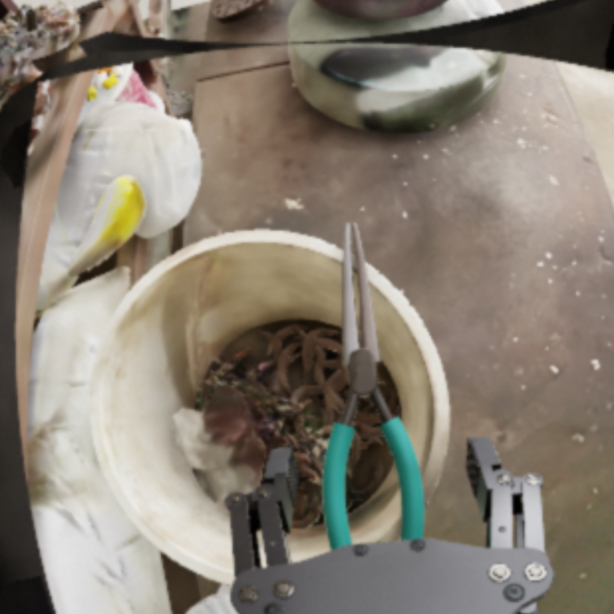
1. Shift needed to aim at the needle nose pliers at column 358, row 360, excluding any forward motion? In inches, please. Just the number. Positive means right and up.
-0.3, 0.4
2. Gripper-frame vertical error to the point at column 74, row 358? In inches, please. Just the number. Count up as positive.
-1.5
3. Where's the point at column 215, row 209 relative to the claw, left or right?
left
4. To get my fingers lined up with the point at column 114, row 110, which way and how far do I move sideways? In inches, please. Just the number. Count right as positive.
-9.0
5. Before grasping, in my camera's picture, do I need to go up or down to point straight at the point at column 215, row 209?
up
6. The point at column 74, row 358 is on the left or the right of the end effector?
left
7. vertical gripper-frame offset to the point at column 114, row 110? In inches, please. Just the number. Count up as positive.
6.1
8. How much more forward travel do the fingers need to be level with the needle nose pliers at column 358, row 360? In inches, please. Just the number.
2.3
